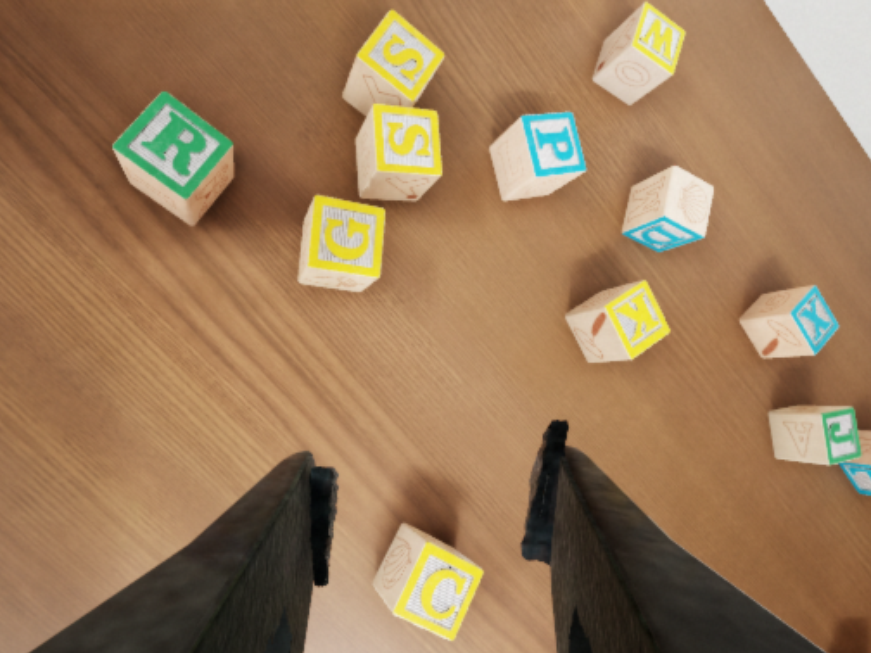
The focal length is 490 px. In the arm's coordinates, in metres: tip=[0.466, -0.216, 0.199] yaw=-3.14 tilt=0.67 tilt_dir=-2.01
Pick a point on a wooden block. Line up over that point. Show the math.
Wooden block: at (657, 206)
Where the gripper would land: (316, 432)
Gap right in the picture ≈ 0.170 m
Gap up in the picture ≈ 0.113 m
Picture right, in the arm's axes = (cos(yaw), sin(yaw)) = (cos(-3.14), sin(-3.14)) = (-1.000, -0.002)
Picture up, in the arm's axes = (-sin(yaw), cos(yaw)) = (0.002, -1.000)
Move = gap right × picture right + gap up × picture up = 0.170 × (-1.000, -0.002) + 0.113 × (0.002, -1.000) = (-0.170, -0.113) m
Target = tip + move = (0.466, -0.216) + (-0.170, -0.113) = (0.296, -0.329) m
Distance to move = √((-0.170)² + (-0.113)²) = 0.204 m
Lined up already (within 0.02 m)? 0.204 ≥ 0.02, so no
